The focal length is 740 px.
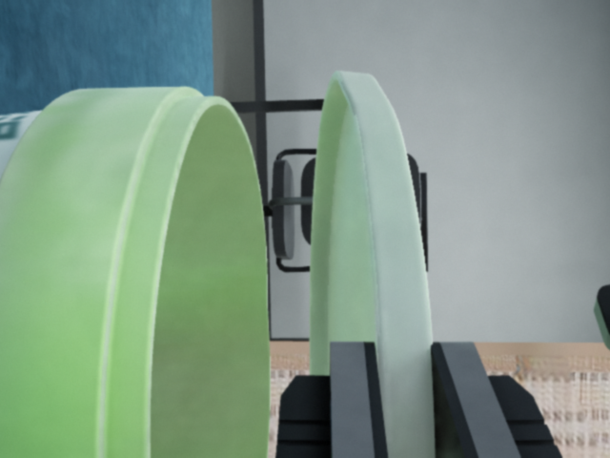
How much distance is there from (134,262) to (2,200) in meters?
0.027

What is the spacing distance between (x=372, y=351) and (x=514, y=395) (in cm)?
2.1

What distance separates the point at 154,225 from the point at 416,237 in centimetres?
4.4

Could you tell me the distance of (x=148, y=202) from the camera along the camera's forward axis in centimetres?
12.9

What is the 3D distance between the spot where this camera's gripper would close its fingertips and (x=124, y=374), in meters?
0.043

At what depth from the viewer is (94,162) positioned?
0.133 meters

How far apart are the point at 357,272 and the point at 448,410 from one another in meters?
0.079

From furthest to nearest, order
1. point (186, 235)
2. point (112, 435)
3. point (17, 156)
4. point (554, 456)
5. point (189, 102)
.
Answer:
1. point (186, 235)
2. point (189, 102)
3. point (17, 156)
4. point (112, 435)
5. point (554, 456)

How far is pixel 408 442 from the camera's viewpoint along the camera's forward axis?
0.106 metres

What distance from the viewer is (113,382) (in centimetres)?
11.6

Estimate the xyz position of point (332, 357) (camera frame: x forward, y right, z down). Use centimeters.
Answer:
(10.7, 0.4, 1.8)

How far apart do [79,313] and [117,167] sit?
28 millimetres

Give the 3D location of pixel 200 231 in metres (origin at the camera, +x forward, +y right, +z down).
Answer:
(0.239, -0.033, 0.001)

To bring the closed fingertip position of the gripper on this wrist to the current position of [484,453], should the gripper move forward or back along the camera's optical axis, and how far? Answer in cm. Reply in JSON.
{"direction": "back", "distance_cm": 2.3}

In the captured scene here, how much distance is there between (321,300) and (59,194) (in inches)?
5.03

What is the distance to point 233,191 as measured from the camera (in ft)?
0.745

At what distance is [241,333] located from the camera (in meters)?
0.251

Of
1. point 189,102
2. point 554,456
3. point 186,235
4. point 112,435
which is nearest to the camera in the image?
point 554,456

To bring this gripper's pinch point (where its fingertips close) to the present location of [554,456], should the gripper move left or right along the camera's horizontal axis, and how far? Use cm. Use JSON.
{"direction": "right", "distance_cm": 1.7}

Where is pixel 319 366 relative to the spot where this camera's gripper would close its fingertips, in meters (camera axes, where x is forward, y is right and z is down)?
(0.133, -0.010, 0.017)

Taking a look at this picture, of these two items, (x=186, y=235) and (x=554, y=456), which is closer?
(x=554, y=456)

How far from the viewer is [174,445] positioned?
24.1 cm

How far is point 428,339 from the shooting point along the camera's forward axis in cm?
11.0

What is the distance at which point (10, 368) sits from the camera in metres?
0.116

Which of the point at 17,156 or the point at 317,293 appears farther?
the point at 317,293

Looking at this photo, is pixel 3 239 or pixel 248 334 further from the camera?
pixel 248 334

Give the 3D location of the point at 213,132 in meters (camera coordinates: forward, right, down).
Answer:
(0.201, -0.025, -0.026)
